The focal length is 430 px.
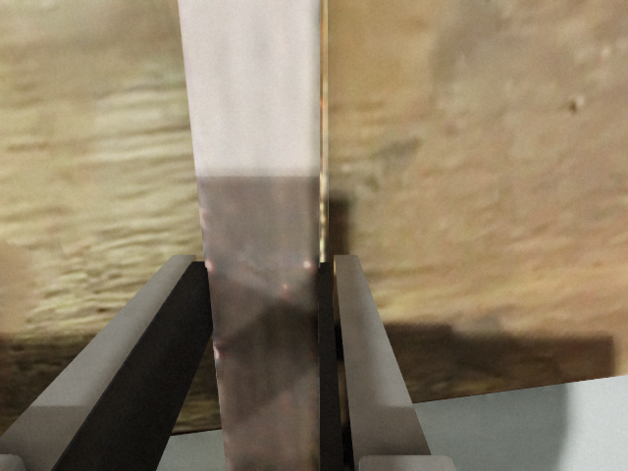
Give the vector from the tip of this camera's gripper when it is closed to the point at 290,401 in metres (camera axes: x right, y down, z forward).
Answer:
(0.004, 0.022, 0.005)

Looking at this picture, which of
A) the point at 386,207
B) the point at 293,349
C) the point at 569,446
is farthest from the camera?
the point at 569,446

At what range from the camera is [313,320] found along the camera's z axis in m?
0.075

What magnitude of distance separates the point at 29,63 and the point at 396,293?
3.82 inches

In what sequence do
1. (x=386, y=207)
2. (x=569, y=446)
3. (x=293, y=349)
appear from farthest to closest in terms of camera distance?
(x=569, y=446) > (x=386, y=207) > (x=293, y=349)

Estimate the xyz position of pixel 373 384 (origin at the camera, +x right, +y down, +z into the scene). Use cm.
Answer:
(0.6, 1.5, 4.4)

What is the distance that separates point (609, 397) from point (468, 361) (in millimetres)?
75

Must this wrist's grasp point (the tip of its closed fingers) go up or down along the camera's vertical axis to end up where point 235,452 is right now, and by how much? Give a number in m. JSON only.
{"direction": "down", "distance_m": 0.034}

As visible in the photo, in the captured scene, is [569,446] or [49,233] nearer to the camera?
[49,233]

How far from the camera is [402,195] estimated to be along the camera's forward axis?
0.325 ft

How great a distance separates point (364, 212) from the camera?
10.1cm

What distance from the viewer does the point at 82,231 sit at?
0.102m

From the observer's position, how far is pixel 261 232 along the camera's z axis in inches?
2.72

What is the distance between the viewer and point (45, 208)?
100mm

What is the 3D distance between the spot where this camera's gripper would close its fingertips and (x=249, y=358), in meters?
0.013

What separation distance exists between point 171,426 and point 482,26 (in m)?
0.091

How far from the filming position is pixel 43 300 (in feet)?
0.357

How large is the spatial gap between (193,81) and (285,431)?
66 millimetres

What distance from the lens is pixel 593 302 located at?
4.29 inches

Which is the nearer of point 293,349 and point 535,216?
point 293,349

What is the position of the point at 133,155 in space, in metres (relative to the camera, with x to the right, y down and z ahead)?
(-0.040, -0.018, 0.096)

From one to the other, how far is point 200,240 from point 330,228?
0.103ft

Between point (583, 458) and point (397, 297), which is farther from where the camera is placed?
point (583, 458)

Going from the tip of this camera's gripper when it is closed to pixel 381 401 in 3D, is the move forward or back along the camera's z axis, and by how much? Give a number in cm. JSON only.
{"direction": "back", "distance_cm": 3.5}

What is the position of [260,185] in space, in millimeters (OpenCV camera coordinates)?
(-8, -8, 66)

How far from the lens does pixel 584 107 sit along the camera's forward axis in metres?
0.092
